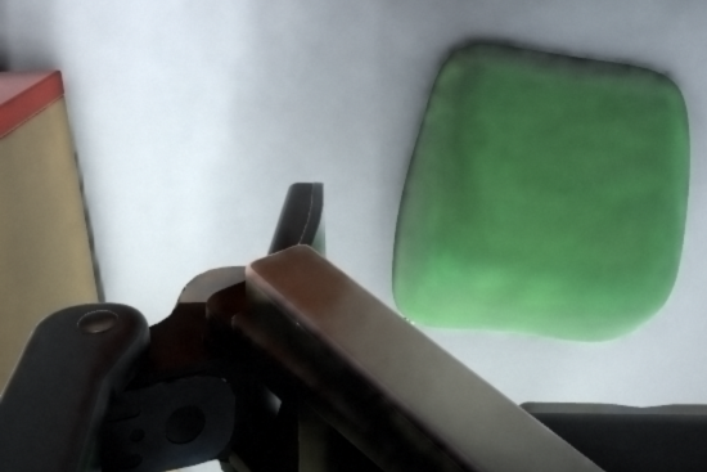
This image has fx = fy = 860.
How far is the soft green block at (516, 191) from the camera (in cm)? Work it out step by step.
True size ≈ 8.3 cm
Endpoints: (405, 178), (686, 213)
Size in pixels = √((686 - 405)² + (213 - 178)²) = 283 px
Distance from the camera = focal length · true size / size in pixels = 860 · 8.3 / 283 = 25.2 cm
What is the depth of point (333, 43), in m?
0.270
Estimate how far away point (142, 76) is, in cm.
27.4
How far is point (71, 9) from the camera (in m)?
0.265
